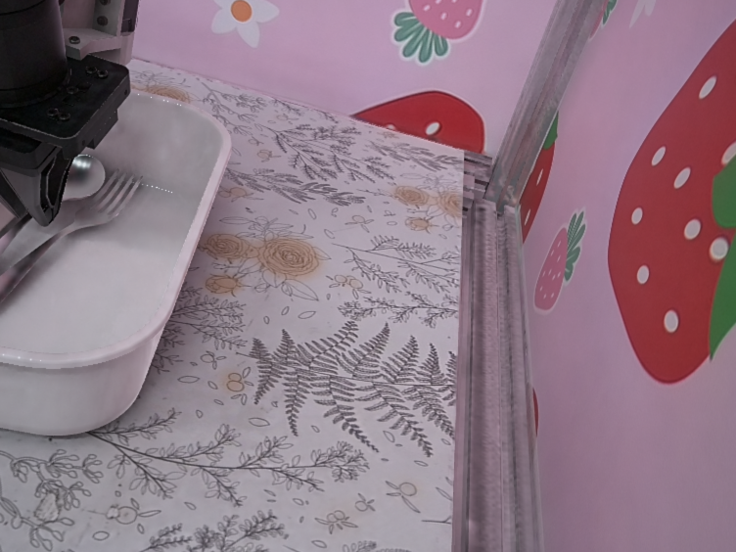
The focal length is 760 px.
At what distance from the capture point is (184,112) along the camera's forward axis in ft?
1.625

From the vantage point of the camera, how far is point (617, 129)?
0.491 metres

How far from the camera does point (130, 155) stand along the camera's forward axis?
20.19 inches

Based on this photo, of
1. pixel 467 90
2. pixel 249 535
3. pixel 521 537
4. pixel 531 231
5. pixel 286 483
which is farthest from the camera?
pixel 467 90

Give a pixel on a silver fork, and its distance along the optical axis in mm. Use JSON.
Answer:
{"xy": [3, 289], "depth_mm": 408}

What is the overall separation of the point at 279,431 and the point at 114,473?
0.272ft

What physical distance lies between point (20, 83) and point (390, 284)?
0.250 metres

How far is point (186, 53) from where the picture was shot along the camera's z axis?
2.360 feet

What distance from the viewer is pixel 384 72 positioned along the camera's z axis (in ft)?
2.318

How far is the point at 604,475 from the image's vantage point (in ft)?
1.191

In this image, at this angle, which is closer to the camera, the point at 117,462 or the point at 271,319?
the point at 117,462

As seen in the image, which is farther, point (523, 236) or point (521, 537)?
point (523, 236)

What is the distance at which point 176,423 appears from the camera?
378 millimetres

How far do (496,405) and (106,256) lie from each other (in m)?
0.269

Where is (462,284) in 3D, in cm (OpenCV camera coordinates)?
(7.8, 0.7, 63.2)

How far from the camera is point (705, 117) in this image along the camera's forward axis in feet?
1.176

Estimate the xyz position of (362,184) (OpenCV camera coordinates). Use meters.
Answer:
(-0.004, -0.072, 0.602)

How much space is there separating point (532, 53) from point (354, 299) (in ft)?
1.066
